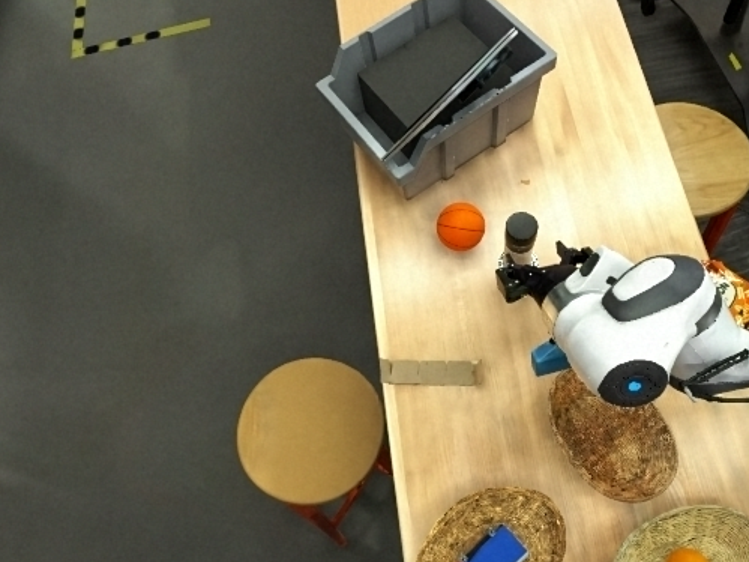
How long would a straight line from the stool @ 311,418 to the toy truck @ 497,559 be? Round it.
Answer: 24 inches
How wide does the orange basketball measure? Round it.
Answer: 3 inches
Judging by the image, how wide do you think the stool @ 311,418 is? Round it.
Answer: 13 inches
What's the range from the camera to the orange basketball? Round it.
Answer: 45 inches
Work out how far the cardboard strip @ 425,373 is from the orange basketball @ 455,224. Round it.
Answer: 10 inches
